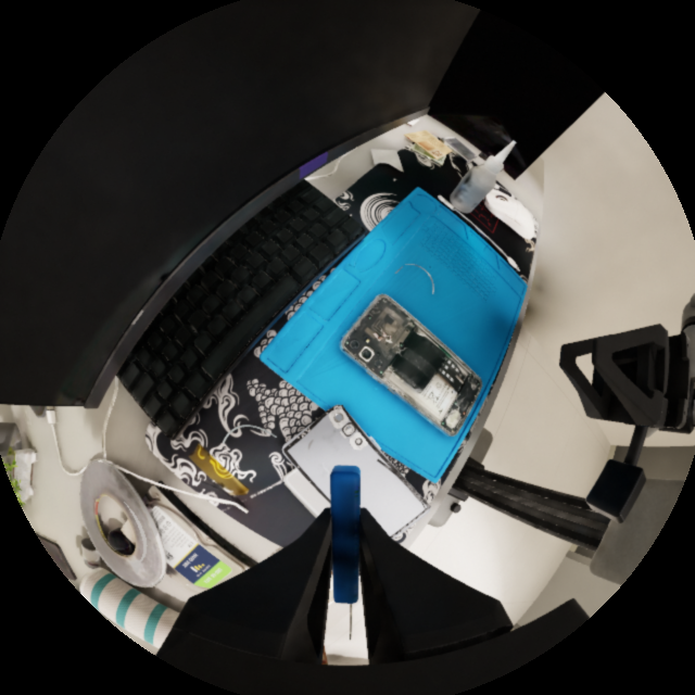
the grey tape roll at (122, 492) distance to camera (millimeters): 157
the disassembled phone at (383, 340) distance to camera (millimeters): 248
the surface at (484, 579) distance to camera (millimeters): 947
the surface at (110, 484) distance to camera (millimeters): 158
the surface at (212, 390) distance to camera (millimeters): 199
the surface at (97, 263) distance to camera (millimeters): 75
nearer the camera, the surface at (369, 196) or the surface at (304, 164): surface at (304, 164)
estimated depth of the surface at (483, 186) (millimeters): 257
